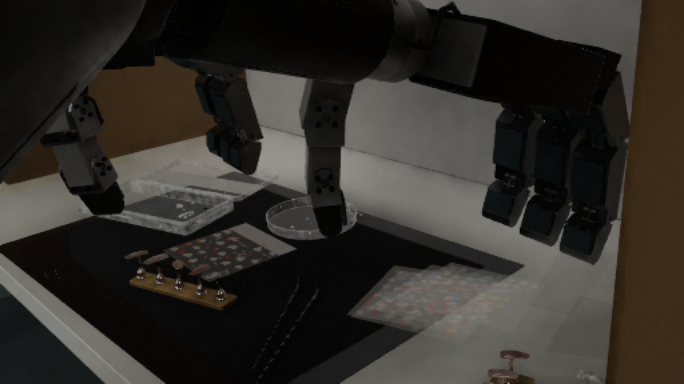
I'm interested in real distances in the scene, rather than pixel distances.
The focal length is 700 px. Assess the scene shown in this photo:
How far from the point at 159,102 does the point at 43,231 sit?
349 mm

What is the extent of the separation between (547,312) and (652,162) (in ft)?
1.294

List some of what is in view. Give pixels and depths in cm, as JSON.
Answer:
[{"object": "clear plastic box", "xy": [231, 184], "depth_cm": 88.9}, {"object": "colorful sticker sheet", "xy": [410, 295], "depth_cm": 61.4}, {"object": "wooden strip", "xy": [205, 299], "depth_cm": 62.3}]

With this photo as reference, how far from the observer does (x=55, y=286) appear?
67.1 centimetres

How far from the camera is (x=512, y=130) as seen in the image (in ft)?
1.656

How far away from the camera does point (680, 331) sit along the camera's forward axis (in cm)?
26.2

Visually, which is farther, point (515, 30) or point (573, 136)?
point (573, 136)

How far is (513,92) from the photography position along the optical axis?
0.334m

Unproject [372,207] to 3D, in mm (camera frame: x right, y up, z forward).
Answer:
(35, -18, 821)

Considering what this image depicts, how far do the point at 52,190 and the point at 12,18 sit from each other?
934 millimetres

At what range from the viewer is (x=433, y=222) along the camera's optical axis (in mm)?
772

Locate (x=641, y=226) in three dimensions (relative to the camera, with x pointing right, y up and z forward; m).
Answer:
(0.092, -0.010, 0.216)

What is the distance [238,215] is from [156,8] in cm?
61.0

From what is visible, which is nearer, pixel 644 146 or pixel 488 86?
pixel 644 146

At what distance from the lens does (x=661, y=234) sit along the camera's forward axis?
22.8cm

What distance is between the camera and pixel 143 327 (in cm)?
59.1

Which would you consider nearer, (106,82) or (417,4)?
(417,4)

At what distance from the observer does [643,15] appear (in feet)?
0.627
